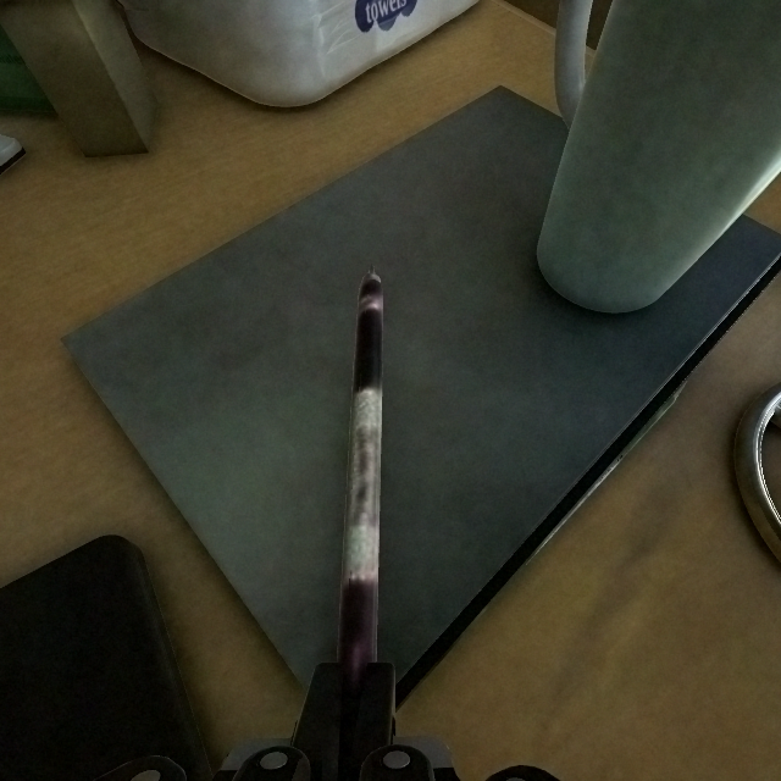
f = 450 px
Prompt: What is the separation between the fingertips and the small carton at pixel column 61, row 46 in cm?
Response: 37.5

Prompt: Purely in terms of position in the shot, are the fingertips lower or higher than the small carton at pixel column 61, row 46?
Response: lower

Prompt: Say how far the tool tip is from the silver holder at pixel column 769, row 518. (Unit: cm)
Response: 19.4

